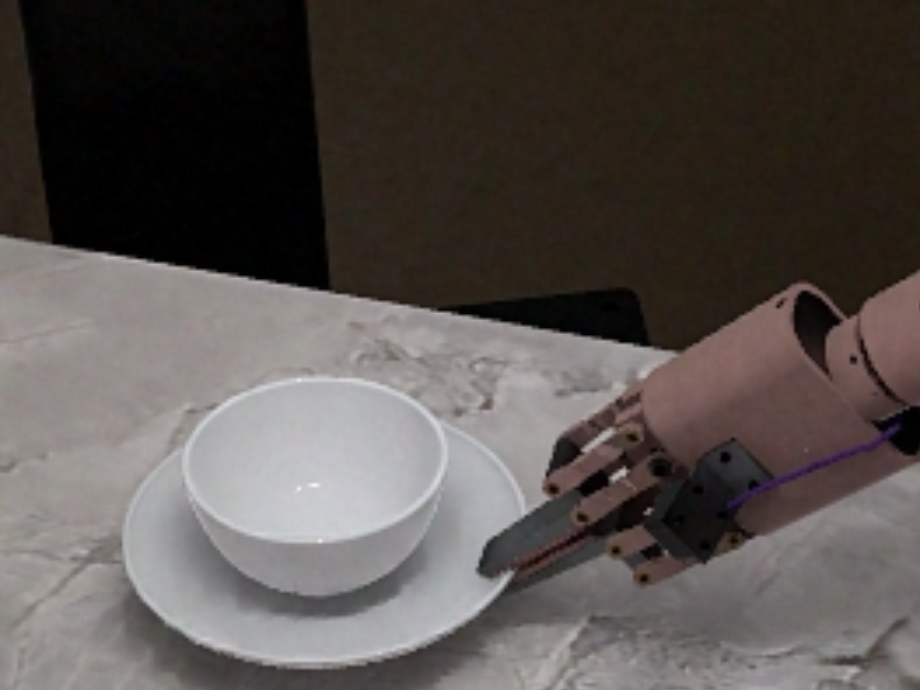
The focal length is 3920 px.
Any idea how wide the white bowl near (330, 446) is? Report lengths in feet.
0.4 ft
